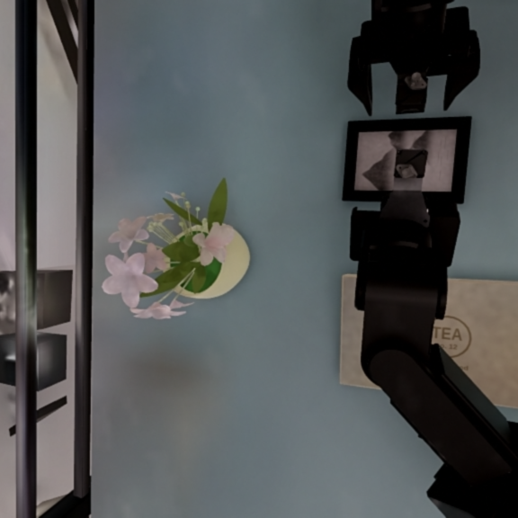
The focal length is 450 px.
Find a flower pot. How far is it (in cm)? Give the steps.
Pixel: (185, 267)
Edge pixels: (111, 273), (237, 232)
Size in pixels = √((237 − 111)² + (273 − 232)²) = 133 px
True size ≈ 18.1 cm
Distance from the camera = focal length × true size / size in pixels = 450 × 18.1 / 133 = 61.2 cm
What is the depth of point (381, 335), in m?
0.40
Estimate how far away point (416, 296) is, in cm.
38.3
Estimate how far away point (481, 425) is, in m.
0.39
